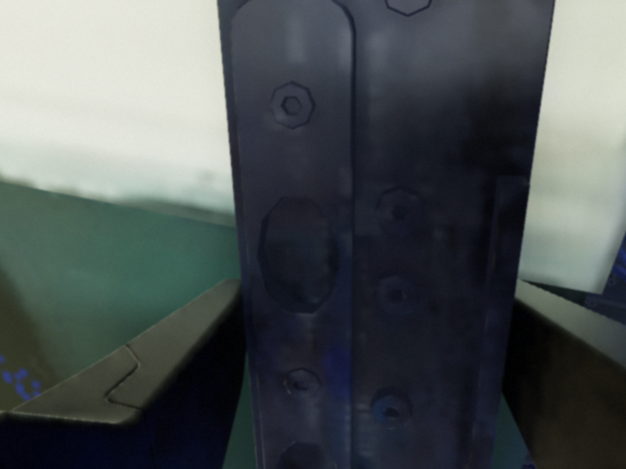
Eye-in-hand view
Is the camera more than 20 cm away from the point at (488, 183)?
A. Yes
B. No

B

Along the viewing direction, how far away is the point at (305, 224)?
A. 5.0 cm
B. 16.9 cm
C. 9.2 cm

C

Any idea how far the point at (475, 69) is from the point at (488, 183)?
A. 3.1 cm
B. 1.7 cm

B

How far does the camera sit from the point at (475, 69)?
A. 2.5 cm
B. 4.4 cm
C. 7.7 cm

C

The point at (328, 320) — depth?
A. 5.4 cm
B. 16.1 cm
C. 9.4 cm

C

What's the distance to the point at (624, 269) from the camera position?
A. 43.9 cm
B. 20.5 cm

B

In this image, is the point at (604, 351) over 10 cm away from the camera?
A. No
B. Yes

A

